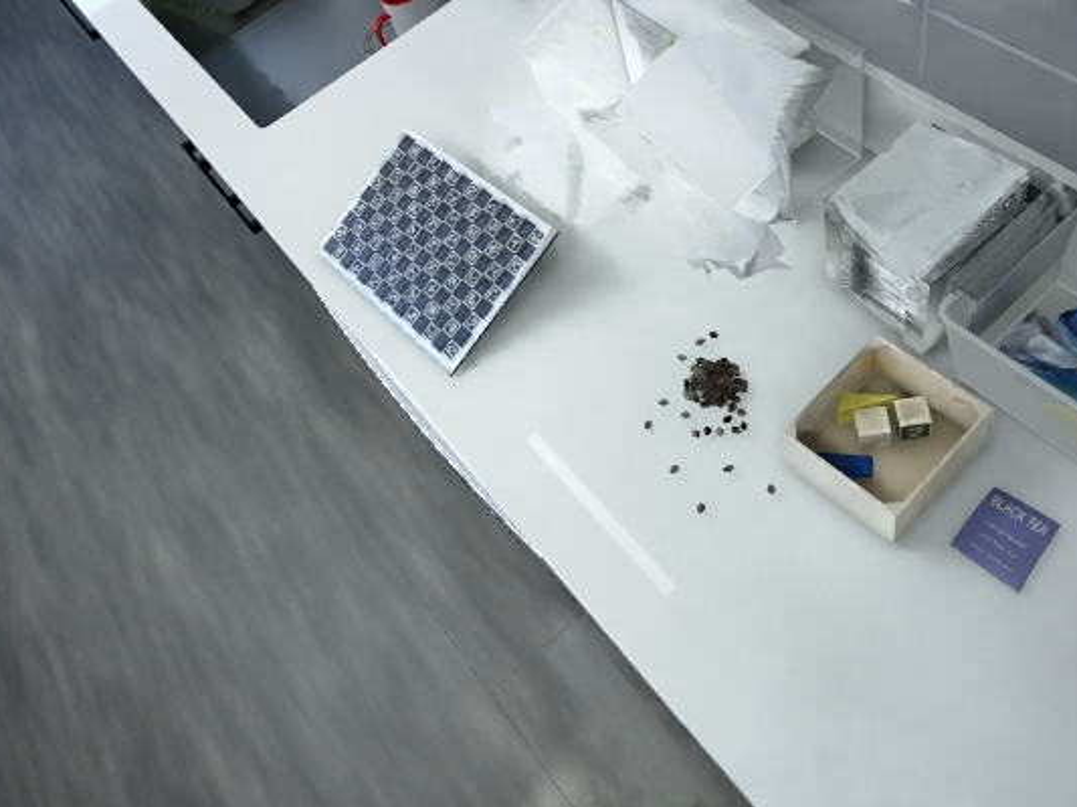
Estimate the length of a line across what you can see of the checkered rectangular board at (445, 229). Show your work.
Real span ≈ 20.2 cm
Opposite edges: (382, 314), (482, 180)
Apparent span = √((482 - 382)² + (314 - 180)²) = 167 px
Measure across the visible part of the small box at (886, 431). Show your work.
Real span ≈ 15.2 cm
Opposite edges: (834, 501), (934, 370)
Apparent span = √((934 - 834)² + (501 - 370)²) = 165 px
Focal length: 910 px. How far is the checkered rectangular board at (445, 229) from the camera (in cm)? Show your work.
Distance from the camera = focal length × real span / apparent span = 910 × 20.2 / 167 = 110.1 cm
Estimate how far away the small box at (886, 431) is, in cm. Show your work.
Distance from the camera = focal length × real span / apparent span = 910 × 15.2 / 165 = 83.8 cm
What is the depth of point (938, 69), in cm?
91.9
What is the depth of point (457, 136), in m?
1.241
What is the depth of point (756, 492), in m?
0.886
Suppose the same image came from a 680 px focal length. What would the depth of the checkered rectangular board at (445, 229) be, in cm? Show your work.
Distance from the camera = focal length × real span / apparent span = 680 × 20.2 / 167 = 82.3 cm
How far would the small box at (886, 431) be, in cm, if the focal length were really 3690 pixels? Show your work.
Distance from the camera = focal length × real span / apparent span = 3690 × 15.2 / 165 = 339.9 cm
